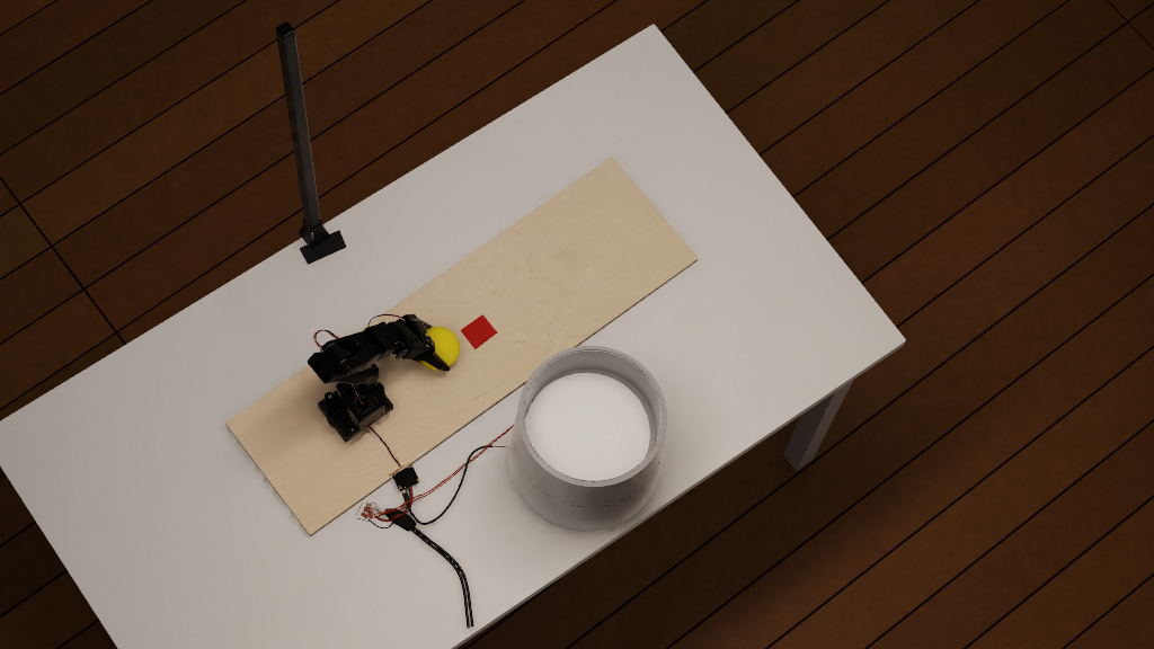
Edge to edge, how wide is the large grey container, in m? Just the number.
0.24
